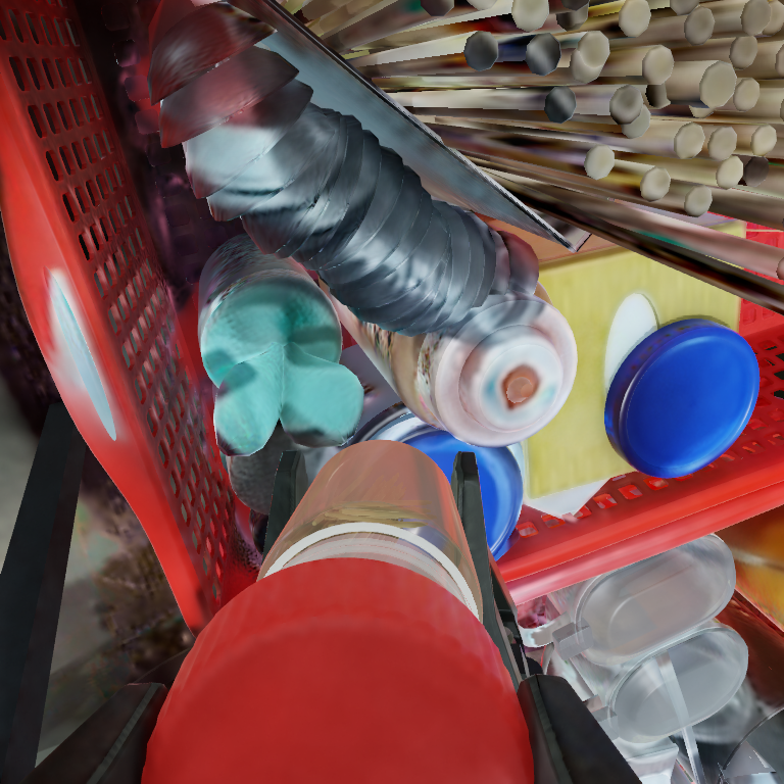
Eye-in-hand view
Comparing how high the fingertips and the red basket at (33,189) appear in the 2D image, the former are lower.
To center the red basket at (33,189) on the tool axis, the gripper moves 10.9 centimeters to the left and 2.5 centimeters up.
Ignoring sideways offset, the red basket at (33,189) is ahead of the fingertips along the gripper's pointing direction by 17.6 centimeters.
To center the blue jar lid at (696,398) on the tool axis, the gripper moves 15.3 centimeters to the right and 9.0 centimeters down.
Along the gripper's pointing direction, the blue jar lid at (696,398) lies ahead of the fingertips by 25.4 centimeters.
